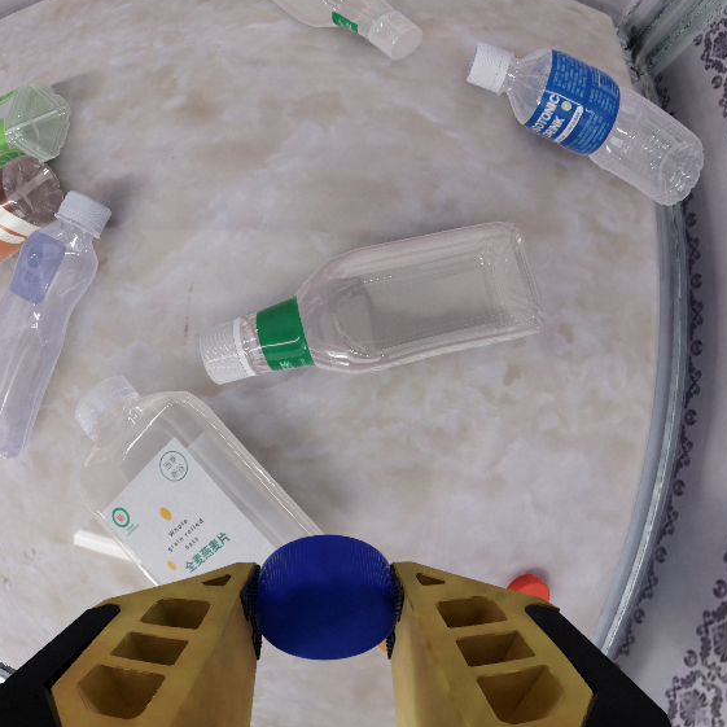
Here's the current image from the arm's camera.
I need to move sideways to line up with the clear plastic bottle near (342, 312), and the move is 0.2 inches to the right.
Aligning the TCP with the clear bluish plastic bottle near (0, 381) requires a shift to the left.
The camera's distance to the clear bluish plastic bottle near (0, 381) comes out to 7.8 inches.
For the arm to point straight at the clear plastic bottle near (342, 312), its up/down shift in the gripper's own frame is 1.6 inches up.
